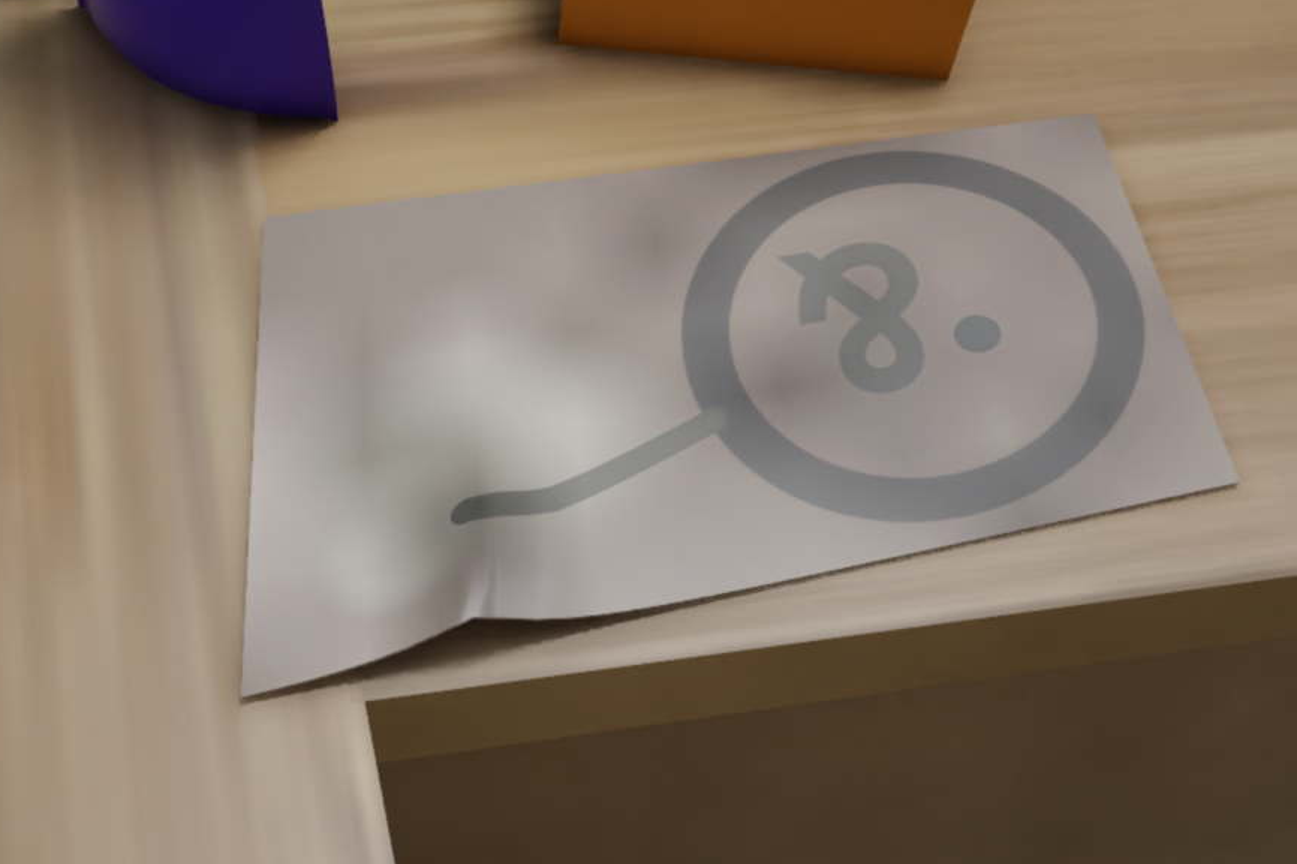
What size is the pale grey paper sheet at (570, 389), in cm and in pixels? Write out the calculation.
Real size ≈ 31.4 cm
Endpoints: (253, 458), (1153, 265)
Size in pixels = √((1153 - 253)² + (458 - 265)²) = 920 px
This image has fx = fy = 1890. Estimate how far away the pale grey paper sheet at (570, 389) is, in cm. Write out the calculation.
Depth = focal length × real size / size in pixels = 1890 × 31.4 / 920 = 64.5 cm
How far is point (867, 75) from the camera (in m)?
0.705
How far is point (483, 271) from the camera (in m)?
0.635
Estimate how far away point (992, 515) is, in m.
0.577
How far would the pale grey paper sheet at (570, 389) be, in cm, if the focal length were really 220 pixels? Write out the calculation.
Depth = focal length × real size / size in pixels = 220 × 31.4 / 920 = 7.5 cm
